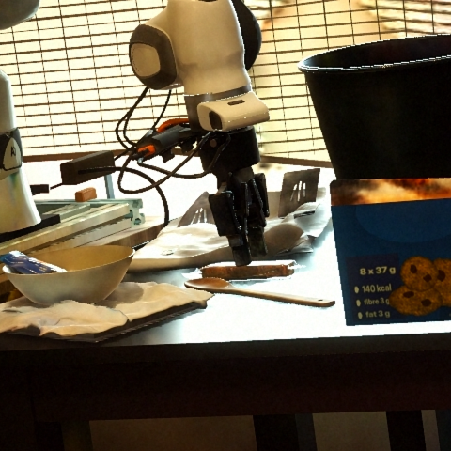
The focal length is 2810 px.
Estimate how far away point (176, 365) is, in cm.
340.2
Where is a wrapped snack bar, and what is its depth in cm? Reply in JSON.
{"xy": [286, 266], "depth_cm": 360.3}
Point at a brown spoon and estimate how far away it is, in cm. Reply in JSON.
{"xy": [215, 287], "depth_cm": 360.3}
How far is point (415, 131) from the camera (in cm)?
348.9
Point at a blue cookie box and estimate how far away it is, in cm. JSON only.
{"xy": [427, 259], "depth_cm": 322.9}
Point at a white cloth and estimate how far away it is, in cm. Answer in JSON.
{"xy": [135, 315], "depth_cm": 340.4}
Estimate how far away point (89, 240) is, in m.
4.132
